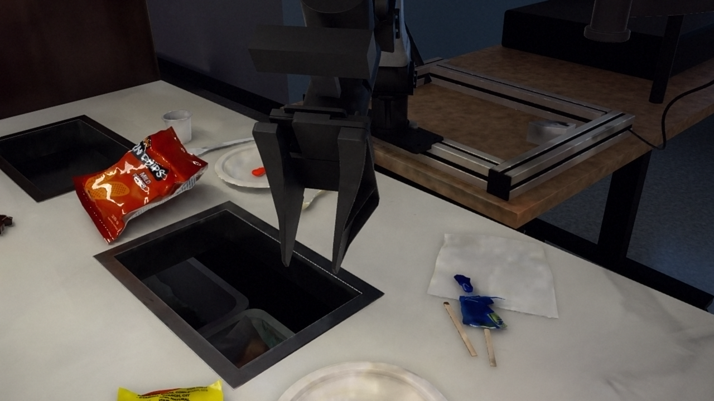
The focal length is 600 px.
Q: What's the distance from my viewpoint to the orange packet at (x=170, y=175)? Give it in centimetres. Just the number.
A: 75.2
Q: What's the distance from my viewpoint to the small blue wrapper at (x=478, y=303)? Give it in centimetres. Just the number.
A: 59.4
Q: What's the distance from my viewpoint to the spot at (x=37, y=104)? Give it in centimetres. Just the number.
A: 112.6
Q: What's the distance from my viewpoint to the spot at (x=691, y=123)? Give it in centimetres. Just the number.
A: 119.7
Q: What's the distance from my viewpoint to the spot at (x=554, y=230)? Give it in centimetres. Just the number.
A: 216.0
